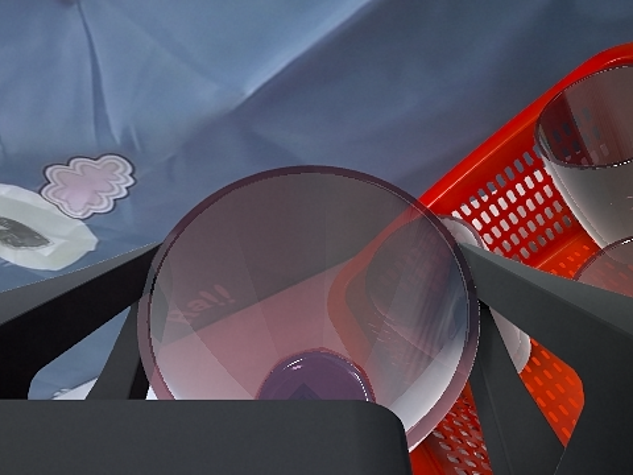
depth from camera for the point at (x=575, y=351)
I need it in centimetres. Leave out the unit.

7.1

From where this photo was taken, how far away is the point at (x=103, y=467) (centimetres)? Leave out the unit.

4.4

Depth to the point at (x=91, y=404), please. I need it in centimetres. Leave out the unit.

4.7

